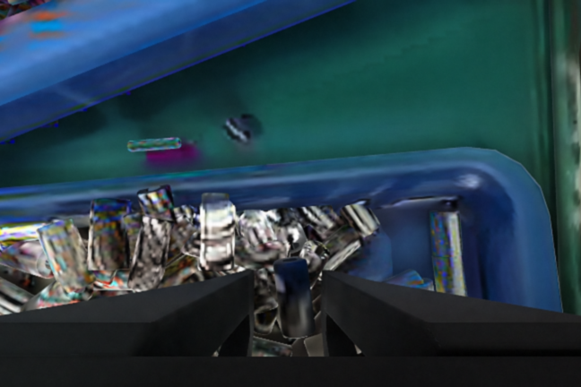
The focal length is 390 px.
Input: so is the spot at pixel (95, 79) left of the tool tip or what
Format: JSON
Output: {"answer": true}
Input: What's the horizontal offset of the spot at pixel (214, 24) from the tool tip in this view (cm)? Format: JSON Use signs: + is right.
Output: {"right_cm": -2}
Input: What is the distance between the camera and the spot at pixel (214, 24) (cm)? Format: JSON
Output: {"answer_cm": 11}
